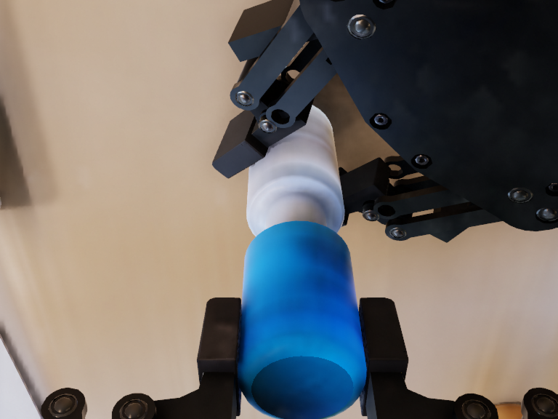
How much distance separates the camera from the point at (462,4)?
a) 119 millimetres
b) 59 millimetres
a
Depth of the point at (312,108) from the viewer?
a) 424 millimetres
b) 631 millimetres
c) 285 millimetres
d) 192 millimetres
d
Camera-to-point at (463,95) range?
a) 135 millimetres
b) 65 millimetres
a
Would the point at (482,65) be more than 210 millimetres from the camera in this shot?
a) No
b) Yes
a
Relative to the camera, is the point at (280,30) farther off than the point at (268,124)?
a) Yes
b) No
b
Checking: how far is the point at (248,188) from my camera right now?
a) 172 millimetres
b) 355 millimetres
a
